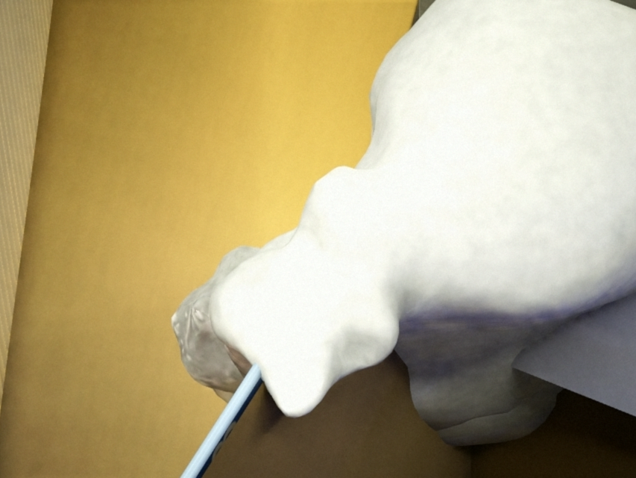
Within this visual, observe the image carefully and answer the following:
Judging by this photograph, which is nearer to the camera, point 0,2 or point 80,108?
point 0,2

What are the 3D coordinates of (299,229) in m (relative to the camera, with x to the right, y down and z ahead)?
(-0.003, -0.002, 0.383)

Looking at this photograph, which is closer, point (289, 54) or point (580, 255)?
point (580, 255)

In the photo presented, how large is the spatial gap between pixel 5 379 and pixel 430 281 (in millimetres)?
293

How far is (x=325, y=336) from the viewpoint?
370 mm

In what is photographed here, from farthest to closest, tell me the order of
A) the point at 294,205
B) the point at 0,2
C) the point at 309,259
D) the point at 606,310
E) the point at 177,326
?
the point at 294,205
the point at 0,2
the point at 177,326
the point at 606,310
the point at 309,259

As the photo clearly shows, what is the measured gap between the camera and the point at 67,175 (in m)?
0.70

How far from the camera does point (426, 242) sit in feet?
1.25

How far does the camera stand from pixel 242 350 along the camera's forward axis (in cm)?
37.2

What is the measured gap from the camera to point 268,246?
0.39 meters

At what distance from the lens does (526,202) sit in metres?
0.39

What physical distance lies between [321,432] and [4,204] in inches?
10.13

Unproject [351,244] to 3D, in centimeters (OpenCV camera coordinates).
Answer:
(0.6, 0.1, 37.6)

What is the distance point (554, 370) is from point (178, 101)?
11.60 inches

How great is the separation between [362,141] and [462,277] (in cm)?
32.5

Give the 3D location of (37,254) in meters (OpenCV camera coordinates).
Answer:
(-0.085, 0.005, 0.681)

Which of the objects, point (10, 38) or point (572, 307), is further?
point (10, 38)

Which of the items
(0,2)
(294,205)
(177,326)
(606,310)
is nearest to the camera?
(606,310)

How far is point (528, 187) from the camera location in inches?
15.21

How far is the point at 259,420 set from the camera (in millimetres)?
372

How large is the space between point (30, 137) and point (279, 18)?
3.94 inches

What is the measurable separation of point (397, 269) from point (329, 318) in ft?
0.05

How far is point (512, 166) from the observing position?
38.7cm
